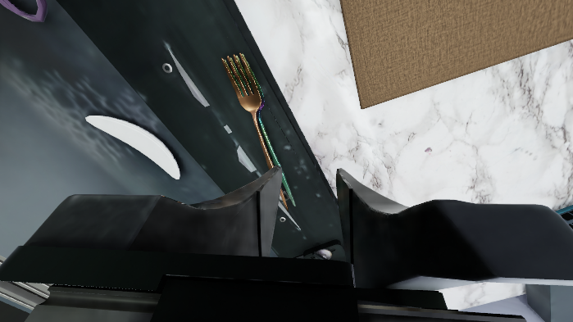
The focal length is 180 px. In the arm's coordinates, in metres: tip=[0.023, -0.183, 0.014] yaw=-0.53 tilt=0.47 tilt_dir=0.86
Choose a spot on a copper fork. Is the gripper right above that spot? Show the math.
Copper fork: pixel (253, 103)
Where the gripper would land: (303, 128)
Offset right in the picture ~ -0.057 m
Offset up in the picture ~ 0.032 m
Picture right, in the arm's axes = (cos(yaw), sin(yaw)) = (cos(-0.53), sin(-0.53)) = (0.863, -0.506)
Picture up, in the arm's axes = (-sin(yaw), cos(yaw)) = (0.506, 0.863)
Move = offset right * picture right + offset up * picture up = -0.057 * (0.863, -0.506) + 0.032 * (0.506, 0.863) = (-0.033, 0.056) m
New position = tip + move = (0.023, -0.183) + (-0.033, 0.056) = (-0.010, -0.127) m
Length of the move = sqrt((-0.033)**2 + 0.056**2) = 0.065 m
Lined up (within 0.02 m)? 0.065 >= 0.02, so no
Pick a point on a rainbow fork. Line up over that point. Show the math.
Rainbow fork: pixel (265, 133)
Where the gripper would land: (303, 128)
Offset right in the picture ~ -0.047 m
Offset up in the picture ~ -0.002 m
Picture right, in the arm's axes = (cos(yaw), sin(yaw)) = (cos(-0.53), sin(-0.53)) = (0.863, -0.506)
Picture up, in the arm's axes = (-sin(yaw), cos(yaw)) = (0.506, 0.863)
Move = offset right * picture right + offset up * picture up = -0.047 * (0.863, -0.506) + (-0.002) * (0.506, 0.863) = (-0.042, 0.022) m
New position = tip + move = (0.023, -0.183) + (-0.042, 0.022) = (-0.019, -0.161) m
Length of the move = sqrt((-0.042)**2 + 0.022**2) = 0.047 m
Lined up already (within 0.02 m)? 0.047 >= 0.02, so no
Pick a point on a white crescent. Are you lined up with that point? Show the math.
White crescent: pixel (132, 137)
Where the gripper would land: (303, 128)
Offset right in the picture ~ -0.202 m
Offset up in the picture ~ -0.001 m
Picture right, in the arm's axes = (cos(yaw), sin(yaw)) = (cos(-0.53), sin(-0.53)) = (0.863, -0.506)
Picture up, in the arm's axes = (-sin(yaw), cos(yaw)) = (0.506, 0.863)
Move = offset right * picture right + offset up * picture up = -0.202 * (0.863, -0.506) + (-0.001) * (0.506, 0.863) = (-0.175, 0.101) m
New position = tip + move = (0.023, -0.183) + (-0.175, 0.101) = (-0.152, -0.082) m
Length of the move = sqrt((-0.175)**2 + 0.101**2) = 0.202 m
Lined up (within 0.02 m)? 0.202 >= 0.02, so no
